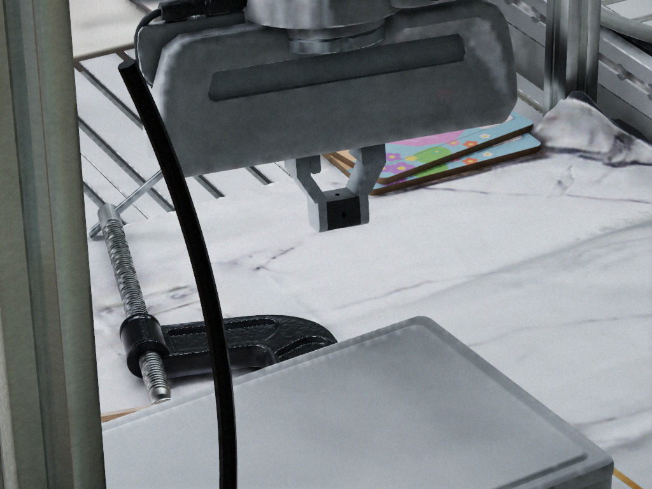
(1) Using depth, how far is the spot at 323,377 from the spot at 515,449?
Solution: 0.11 meters
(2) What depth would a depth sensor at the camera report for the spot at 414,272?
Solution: 1.82 meters
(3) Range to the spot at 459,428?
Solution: 1.28 meters
